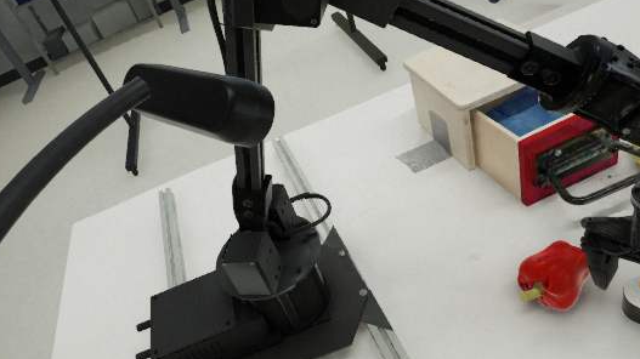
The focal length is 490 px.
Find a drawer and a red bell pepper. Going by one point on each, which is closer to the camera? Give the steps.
Drawer: pixel (553, 167), depth ~ 52.2 cm
Red bell pepper: pixel (556, 266), depth ~ 43.8 cm
Comparison: 43.8 < 52.2
Answer: red bell pepper
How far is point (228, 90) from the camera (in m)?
0.200
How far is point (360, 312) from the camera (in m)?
0.504
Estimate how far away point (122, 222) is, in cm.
83.3
